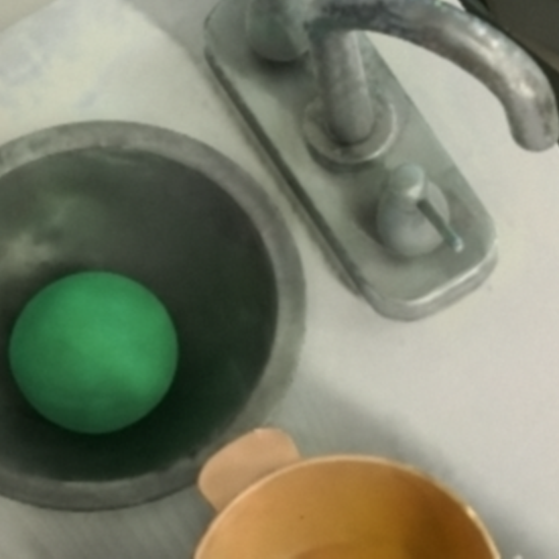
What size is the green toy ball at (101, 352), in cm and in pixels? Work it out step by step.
Real size ≈ 6.5 cm
Edges: (10, 352), (176, 352)
Size in the image = 176 − 10 = 166 px
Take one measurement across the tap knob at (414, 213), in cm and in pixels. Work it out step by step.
Real size ≈ 2.8 cm
Edges: (378, 228), (446, 201)
Size in the image = √((446 − 378)² + (228 − 201)²) = 73 px
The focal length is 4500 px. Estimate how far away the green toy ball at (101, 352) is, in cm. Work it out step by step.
Distance = focal length × real size / size in the image = 4500 × 6.5 / 166 = 176.2 cm
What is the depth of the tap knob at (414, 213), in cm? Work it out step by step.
Distance = focal length × real size / size in the image = 4500 × 2.8 / 73 = 172.6 cm
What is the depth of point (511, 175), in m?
1.777
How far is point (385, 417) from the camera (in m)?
1.739
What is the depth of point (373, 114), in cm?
176.4
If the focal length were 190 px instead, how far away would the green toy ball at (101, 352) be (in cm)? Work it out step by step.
Distance = focal length × real size / size in the image = 190 × 6.5 / 166 = 7.4 cm
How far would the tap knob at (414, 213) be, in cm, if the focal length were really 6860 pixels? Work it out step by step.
Distance = focal length × real size / size in the image = 6860 × 2.8 / 73 = 263.1 cm
